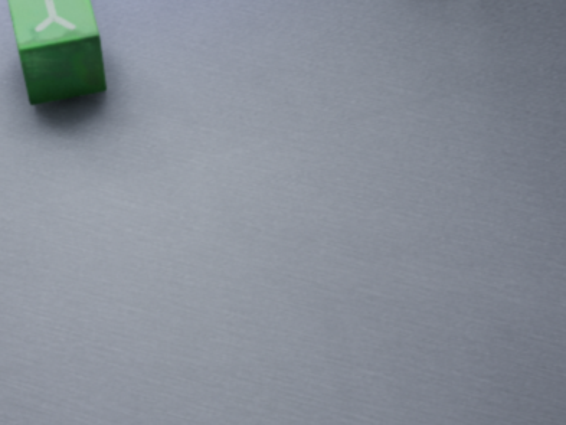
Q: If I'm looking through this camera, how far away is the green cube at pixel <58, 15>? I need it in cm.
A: 37.9cm
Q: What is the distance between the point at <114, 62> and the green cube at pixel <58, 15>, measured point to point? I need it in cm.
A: 3.4cm
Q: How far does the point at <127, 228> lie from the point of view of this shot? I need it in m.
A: 0.360m
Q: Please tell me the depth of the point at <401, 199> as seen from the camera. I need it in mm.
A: 373mm
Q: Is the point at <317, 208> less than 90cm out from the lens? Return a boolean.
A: True
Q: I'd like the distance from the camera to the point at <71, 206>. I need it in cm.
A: 36.4cm
